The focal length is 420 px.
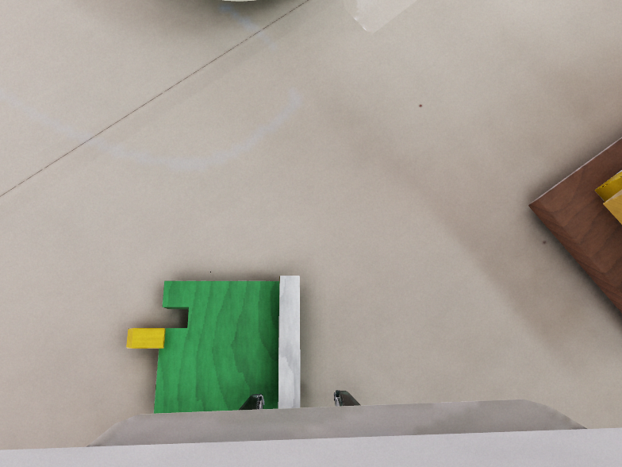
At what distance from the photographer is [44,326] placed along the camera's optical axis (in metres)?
0.153

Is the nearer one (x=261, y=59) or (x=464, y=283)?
(x=464, y=283)

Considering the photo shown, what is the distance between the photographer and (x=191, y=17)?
19.4 centimetres

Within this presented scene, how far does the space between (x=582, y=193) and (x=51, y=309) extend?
21.2 cm

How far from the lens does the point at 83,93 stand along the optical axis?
181 millimetres

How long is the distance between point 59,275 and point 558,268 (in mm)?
198

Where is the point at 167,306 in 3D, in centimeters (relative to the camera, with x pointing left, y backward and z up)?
(5.3, -14.9, -2.7)

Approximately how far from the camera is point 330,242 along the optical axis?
0.553ft

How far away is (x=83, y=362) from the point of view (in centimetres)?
15.0

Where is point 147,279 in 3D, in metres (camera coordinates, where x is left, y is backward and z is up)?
(0.064, -0.160, -0.018)

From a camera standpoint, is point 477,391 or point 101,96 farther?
point 101,96

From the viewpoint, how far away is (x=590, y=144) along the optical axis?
0.614 feet

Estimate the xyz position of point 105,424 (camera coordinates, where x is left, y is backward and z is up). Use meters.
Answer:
(0.074, -0.145, -0.069)

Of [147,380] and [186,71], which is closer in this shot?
[147,380]

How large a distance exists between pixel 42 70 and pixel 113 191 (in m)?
0.069

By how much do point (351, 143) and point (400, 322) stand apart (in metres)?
0.078

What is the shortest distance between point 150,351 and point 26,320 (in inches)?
1.94

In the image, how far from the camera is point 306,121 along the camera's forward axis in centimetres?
18.3

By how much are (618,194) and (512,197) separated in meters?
0.043

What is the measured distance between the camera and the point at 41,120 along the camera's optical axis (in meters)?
0.176

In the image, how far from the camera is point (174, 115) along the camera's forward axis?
180 mm
